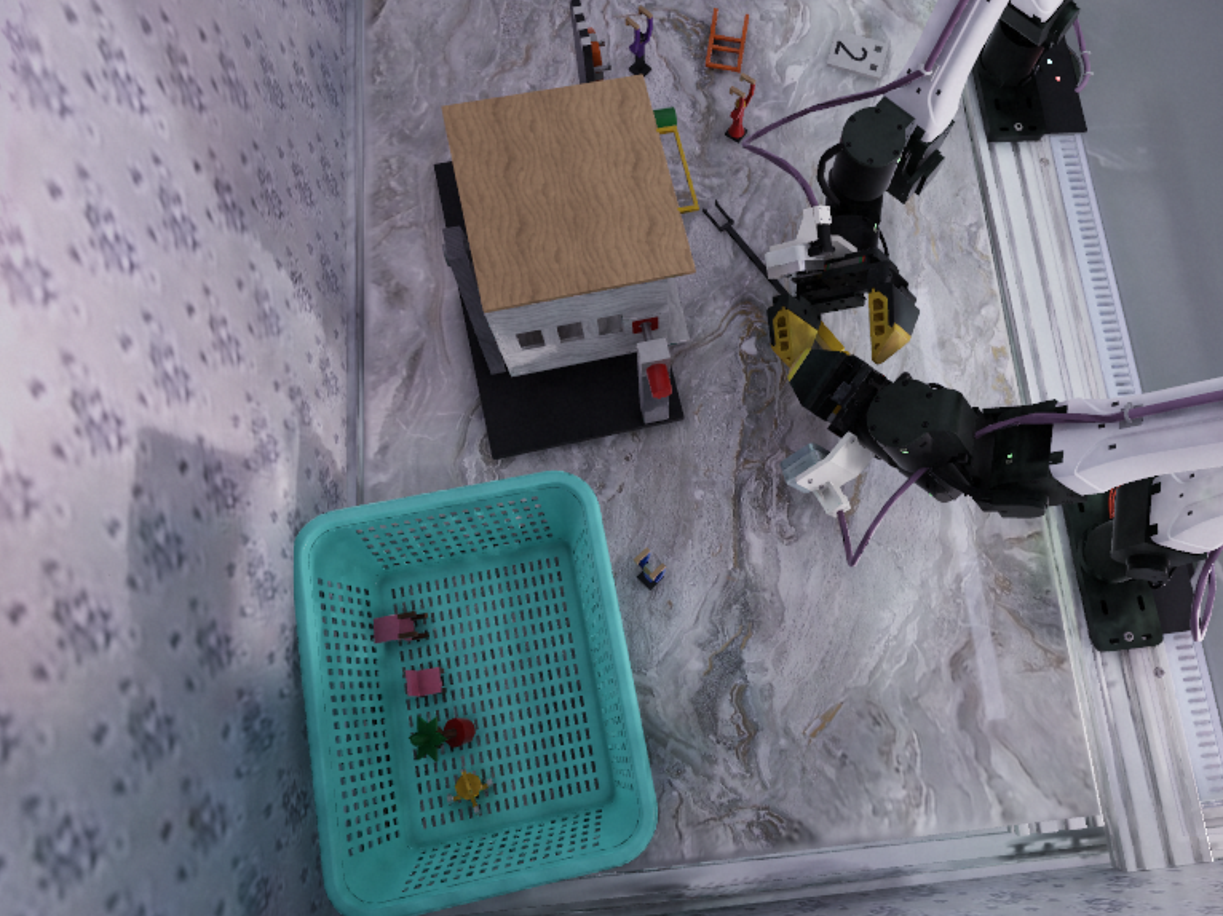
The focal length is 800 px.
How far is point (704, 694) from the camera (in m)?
0.80
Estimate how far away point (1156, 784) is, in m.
0.81
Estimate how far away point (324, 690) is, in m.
0.68
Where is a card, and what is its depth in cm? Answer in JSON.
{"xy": [843, 55], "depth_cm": 97.4}
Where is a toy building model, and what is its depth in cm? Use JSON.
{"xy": [585, 227], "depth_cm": 67.3}
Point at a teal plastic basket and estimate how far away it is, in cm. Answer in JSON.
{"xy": [623, 809], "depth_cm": 71.9}
